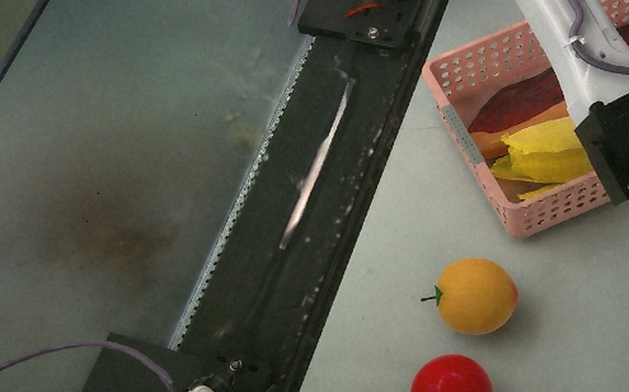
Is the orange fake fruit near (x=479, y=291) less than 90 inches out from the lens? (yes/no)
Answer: Yes.
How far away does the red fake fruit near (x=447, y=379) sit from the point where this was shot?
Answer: 39.8 inches.
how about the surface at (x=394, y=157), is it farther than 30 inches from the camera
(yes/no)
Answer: Yes.
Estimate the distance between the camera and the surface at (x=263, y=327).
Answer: 45.5 inches.
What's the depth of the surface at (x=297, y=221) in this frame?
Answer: 47.9 inches.
